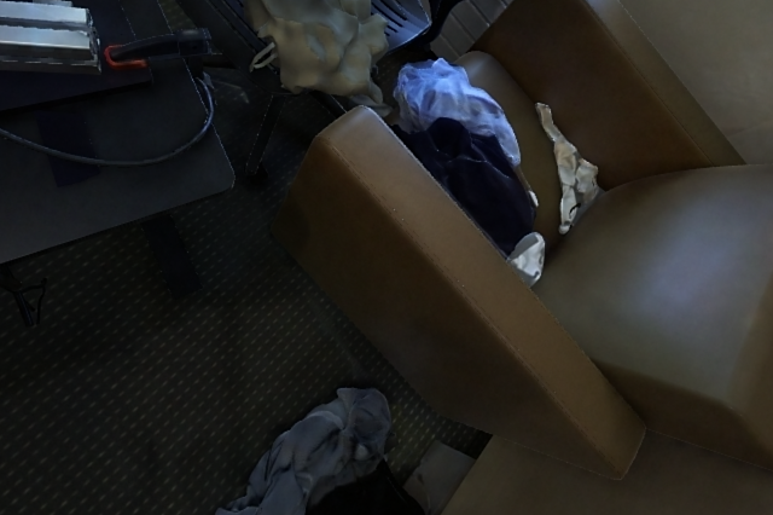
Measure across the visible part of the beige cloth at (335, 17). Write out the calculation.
Real span ≈ 28.2 cm
Endpoints: (242, 6), (387, 24)
Apparent span = sqrt((387 - 242)^2 + (24 - 6)^2) = 146 px
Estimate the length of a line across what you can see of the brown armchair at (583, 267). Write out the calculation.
Real span ≈ 88.4 cm
Endpoints: (455, 420), (710, 117)
Apparent span = sqrt((710 - 455)^2 + (420 - 117)^2) = 396 px
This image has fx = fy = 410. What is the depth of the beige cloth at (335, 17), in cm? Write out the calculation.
Distance = focal length * real span / apparent span = 410 * 28.2 / 146 = 79.2 cm
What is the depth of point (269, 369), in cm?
113.9
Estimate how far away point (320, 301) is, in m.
1.229
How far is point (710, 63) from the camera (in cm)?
99.6
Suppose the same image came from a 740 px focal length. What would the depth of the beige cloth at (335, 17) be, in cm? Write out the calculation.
Distance = focal length * real span / apparent span = 740 * 28.2 / 146 = 142.9 cm
